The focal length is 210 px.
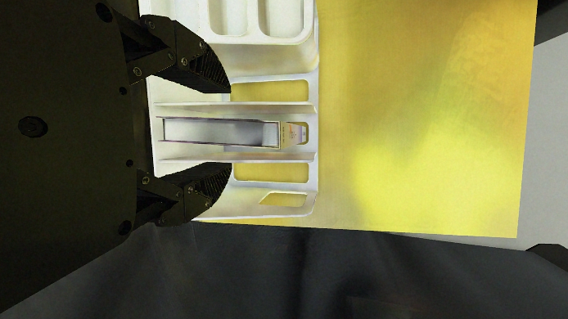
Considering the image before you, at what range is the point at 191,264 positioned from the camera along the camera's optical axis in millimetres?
609

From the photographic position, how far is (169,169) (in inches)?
13.07

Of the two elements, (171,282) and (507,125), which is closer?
(507,125)

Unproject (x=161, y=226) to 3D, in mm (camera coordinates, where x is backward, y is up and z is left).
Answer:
(-108, -34, 63)

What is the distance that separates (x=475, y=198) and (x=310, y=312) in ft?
1.669

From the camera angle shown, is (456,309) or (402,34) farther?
(456,309)

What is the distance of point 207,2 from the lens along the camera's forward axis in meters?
0.279

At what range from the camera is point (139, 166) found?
1.600ft

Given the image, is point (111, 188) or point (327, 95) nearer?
point (111, 188)

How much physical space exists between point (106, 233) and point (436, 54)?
50.2cm

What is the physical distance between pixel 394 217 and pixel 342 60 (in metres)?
0.336

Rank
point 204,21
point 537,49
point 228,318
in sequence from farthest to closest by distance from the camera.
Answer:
point 537,49 > point 228,318 > point 204,21

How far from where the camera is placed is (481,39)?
0.352 meters

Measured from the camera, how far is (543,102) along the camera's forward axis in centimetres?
91.6

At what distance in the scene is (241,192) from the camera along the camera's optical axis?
441mm

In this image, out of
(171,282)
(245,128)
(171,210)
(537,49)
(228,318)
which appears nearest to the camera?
(171,210)

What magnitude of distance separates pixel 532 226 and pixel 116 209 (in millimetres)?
1603

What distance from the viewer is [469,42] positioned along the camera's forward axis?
35.6cm

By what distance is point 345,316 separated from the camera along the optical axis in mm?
583

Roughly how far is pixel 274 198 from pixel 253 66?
0.921 feet

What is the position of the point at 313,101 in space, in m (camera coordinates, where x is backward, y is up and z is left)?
(-0.422, 0.122, -0.061)

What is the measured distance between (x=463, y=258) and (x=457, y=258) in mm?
32

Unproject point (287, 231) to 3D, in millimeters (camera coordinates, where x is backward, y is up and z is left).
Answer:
(-1060, -366, -21)
